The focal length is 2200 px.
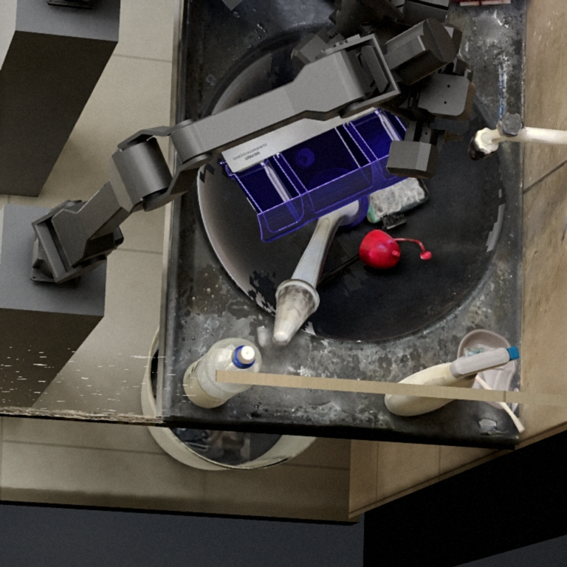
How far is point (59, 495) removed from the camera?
12.114ft

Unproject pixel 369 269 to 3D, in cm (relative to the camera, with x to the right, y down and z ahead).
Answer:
(12.3, -2.0, 315.7)

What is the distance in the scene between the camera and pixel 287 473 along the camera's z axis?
12.443 ft

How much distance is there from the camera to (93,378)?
3.75 meters

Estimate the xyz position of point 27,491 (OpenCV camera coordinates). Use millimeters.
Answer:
(-428, 348, 3681)

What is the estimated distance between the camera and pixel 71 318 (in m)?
2.91

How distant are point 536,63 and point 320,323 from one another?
469 millimetres

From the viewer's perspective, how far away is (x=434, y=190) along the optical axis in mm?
3169

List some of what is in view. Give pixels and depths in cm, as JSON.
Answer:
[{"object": "off-white bucket", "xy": [171, 444], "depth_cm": 360.3}, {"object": "cream tap", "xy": [479, 150], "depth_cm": 276.0}]

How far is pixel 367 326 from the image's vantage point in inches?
120.99

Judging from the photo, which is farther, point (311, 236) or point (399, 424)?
point (311, 236)

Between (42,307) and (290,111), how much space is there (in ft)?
1.81

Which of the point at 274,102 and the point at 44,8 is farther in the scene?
the point at 44,8

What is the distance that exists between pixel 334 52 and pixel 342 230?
718mm

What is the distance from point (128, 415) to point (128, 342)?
911mm

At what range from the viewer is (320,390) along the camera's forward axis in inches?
115.73

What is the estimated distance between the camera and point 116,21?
9.778 feet
